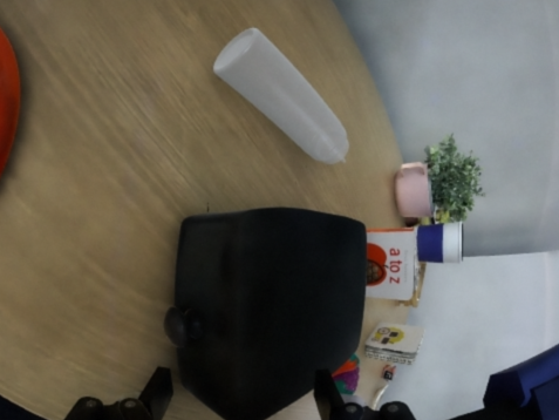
what is distance between the white travel cup at (447,243) and the surface at (320,255)
Roughly is fine.
16 inches
If I drew a straight line from the squeeze bottle at (306,108) to the surface at (273,14), how long would it be? Roughly is fine.
7 inches
How far off is the squeeze bottle at (306,108) from whoever took this picture? Roughly is fine.
9 inches
Distance between the green potted plant at (447,197) and the black box at (239,297) please
Roughly is fine.
21 inches
Tell me the distance from the viewpoint to the white travel cup at (447,243). Roughly is fine.
18 inches
Is the black box at (239,297) less than 10 inches from the camera? Reply YES or NO.
YES
Is the green potted plant at (447,197) nearer the camera than the surface at (54,257) is? Reply YES or NO.
NO
What's the depth of the surface at (273,14) in this frame? Roughly is fine.
11 inches
